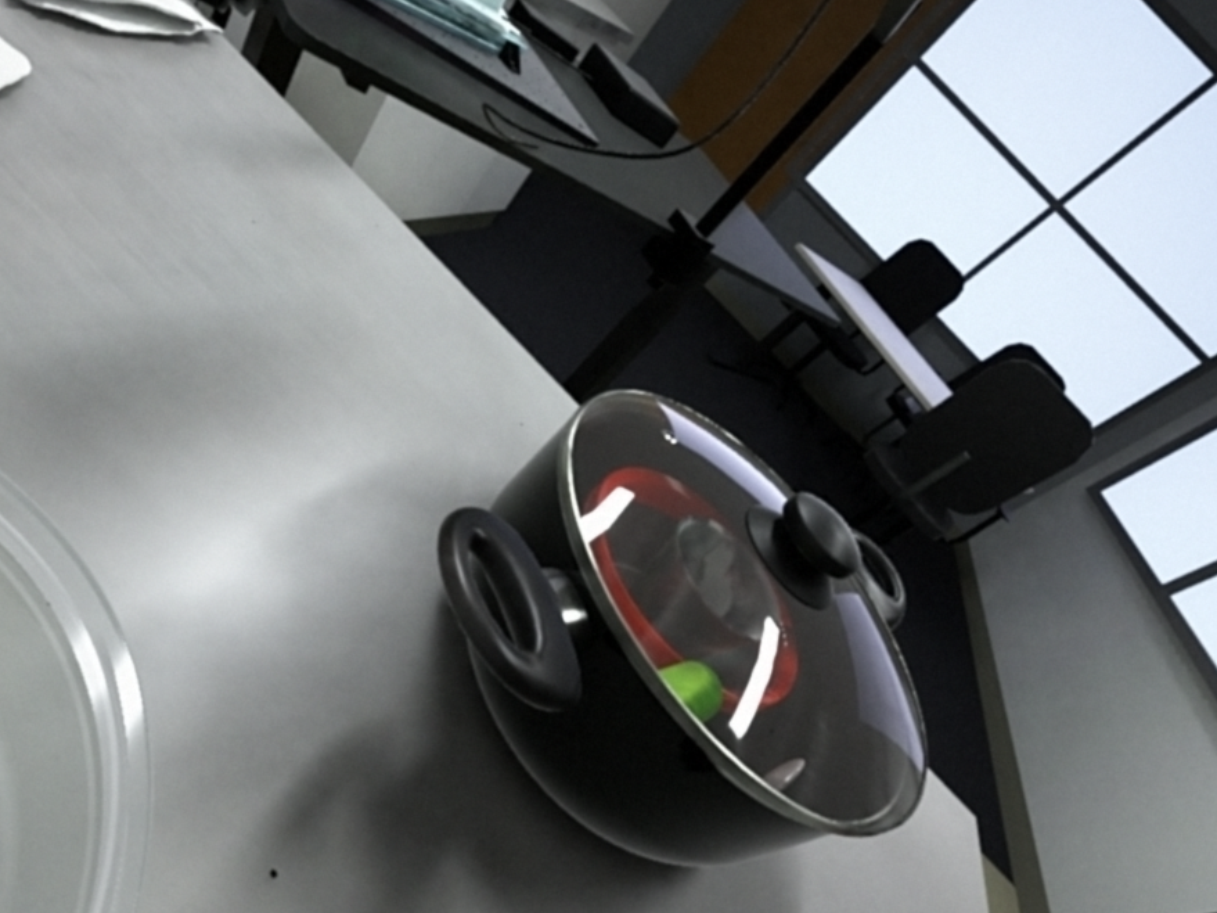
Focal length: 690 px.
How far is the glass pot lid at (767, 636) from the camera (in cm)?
31.6
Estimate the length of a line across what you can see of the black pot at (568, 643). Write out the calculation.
Real span: about 19.5 cm
Opposite edges: (502, 490), (711, 865)
Apparent span = sqrt((711 - 502)^2 + (865 - 490)^2) = 429 px
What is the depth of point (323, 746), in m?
0.28
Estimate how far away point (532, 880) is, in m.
0.31
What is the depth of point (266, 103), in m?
0.57
